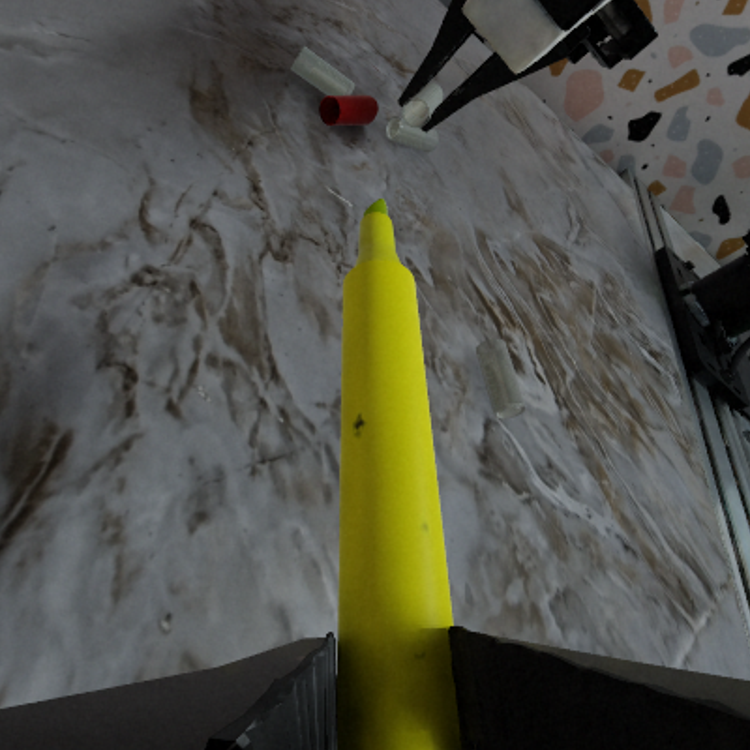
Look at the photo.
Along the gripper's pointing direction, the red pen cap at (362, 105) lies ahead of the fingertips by 22.3 centimetres.
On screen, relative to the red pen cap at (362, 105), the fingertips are lower.
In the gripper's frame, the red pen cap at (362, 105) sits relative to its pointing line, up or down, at 19.9 centimetres up.
